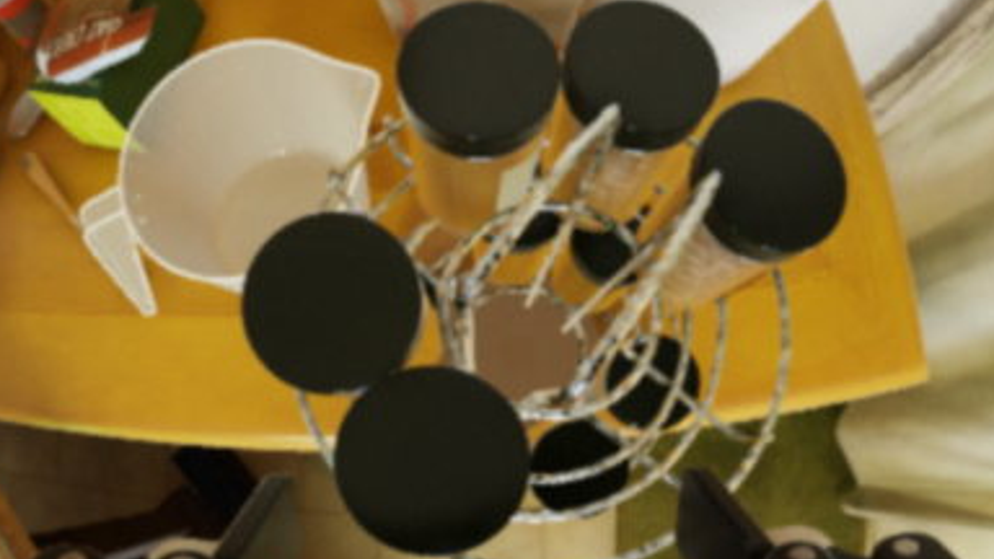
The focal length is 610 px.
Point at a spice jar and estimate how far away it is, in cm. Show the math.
Pixel: (467, 192)
Edge pixels: (414, 175), (530, 181)
Apparent size = √((530 - 414)² + (181 - 175)²) = 116 px
True size ≈ 3.7 cm
Depth = focal length · true size / apparent size = 610 · 3.7 / 116 = 19.5 cm
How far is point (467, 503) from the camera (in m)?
0.122
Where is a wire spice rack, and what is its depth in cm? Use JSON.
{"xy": [485, 337], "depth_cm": 35.8}
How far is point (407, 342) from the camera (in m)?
0.134
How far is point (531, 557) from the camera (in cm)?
105.9
